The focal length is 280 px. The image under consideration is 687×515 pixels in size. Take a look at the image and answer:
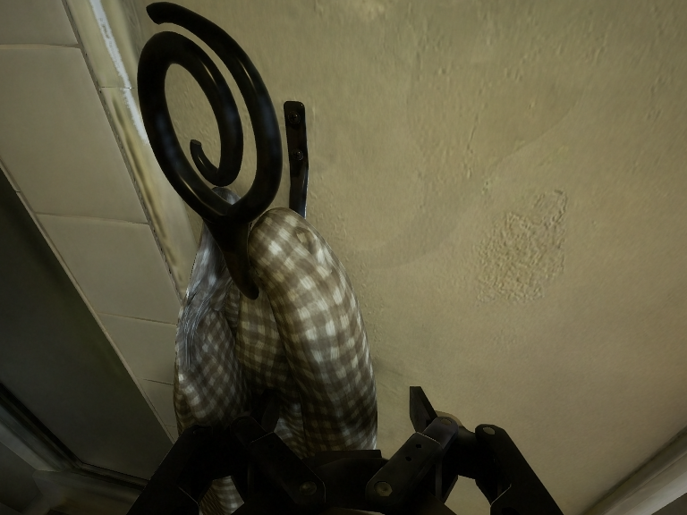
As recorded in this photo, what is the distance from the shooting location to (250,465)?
0.116 m

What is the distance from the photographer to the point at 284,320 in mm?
135

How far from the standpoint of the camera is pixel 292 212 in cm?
14.1

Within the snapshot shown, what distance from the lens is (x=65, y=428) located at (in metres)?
0.790

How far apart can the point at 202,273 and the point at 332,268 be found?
59 millimetres

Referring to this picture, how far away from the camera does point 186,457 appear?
0.372 ft

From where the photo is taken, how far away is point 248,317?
0.150 meters

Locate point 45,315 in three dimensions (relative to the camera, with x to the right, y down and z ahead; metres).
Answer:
(-0.538, 0.104, 0.499)

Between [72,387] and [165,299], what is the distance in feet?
2.161

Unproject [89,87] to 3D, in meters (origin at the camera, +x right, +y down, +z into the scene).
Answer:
(-0.150, -0.101, 0.164)

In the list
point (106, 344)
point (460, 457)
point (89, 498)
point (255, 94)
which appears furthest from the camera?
point (89, 498)

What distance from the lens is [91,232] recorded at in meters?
0.225

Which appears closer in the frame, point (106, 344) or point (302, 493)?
point (302, 493)

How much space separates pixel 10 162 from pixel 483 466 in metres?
0.360

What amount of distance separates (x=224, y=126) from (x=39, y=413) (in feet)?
3.784

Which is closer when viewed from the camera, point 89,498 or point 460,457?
point 460,457

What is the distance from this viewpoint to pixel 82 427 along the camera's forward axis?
2.493 ft
